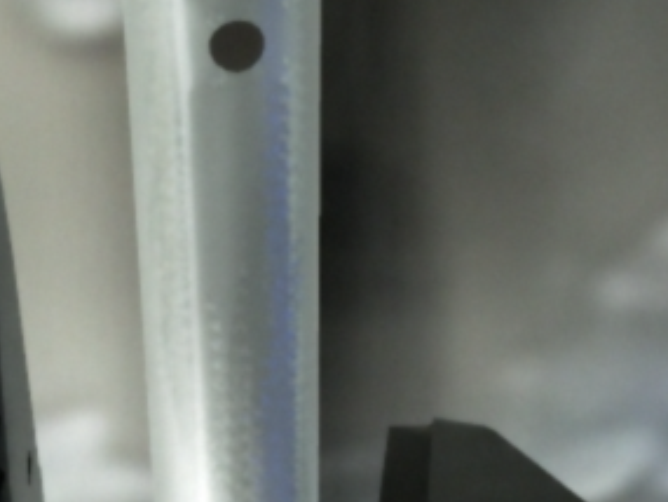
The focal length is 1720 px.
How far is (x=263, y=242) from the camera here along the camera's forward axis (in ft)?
0.329

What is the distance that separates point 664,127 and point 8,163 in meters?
0.042

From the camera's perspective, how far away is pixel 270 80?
9.5 centimetres

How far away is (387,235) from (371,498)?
2.3 centimetres

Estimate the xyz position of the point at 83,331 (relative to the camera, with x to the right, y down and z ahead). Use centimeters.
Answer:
(-1.7, 0.6, 11.8)

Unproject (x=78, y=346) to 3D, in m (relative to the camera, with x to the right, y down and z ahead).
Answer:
(-0.018, 0.007, 0.119)

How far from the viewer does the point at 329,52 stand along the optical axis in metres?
0.107

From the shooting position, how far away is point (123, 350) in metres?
0.119

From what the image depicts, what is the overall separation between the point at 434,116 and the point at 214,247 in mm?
18

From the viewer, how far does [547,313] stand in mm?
118

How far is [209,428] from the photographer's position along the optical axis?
107 mm

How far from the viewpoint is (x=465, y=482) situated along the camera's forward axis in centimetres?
8.7

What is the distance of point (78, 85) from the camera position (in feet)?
0.354

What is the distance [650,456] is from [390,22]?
40 millimetres

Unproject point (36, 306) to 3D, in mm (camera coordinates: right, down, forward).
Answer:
(-20, 4, 117)

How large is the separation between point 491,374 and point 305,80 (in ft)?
0.106

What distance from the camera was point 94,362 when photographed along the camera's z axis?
0.392 feet
